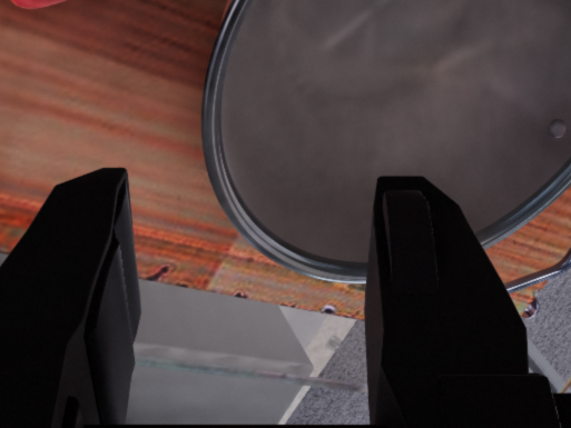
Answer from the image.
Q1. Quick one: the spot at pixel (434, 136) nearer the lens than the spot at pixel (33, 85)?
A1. No

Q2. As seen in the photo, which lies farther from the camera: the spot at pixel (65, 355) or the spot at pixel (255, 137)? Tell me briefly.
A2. The spot at pixel (255, 137) is the more distant one.

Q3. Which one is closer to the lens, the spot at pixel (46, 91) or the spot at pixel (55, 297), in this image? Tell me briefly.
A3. The spot at pixel (55, 297) is nearer the lens.

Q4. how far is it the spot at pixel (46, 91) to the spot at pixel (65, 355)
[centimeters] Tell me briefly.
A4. 9.3 cm or so.

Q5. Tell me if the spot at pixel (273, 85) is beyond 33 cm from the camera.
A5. No

